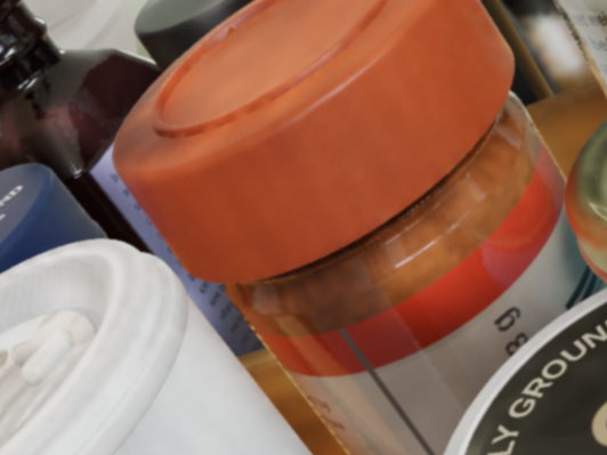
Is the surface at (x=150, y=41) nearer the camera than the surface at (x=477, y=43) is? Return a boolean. false
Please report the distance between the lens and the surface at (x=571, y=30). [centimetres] ~21.9 cm
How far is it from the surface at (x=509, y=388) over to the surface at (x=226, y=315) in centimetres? ~15.3 cm
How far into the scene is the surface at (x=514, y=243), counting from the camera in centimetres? ~17.5 cm
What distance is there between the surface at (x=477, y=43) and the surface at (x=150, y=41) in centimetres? ~8.2 cm
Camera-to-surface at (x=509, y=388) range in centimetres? ~13.8 cm
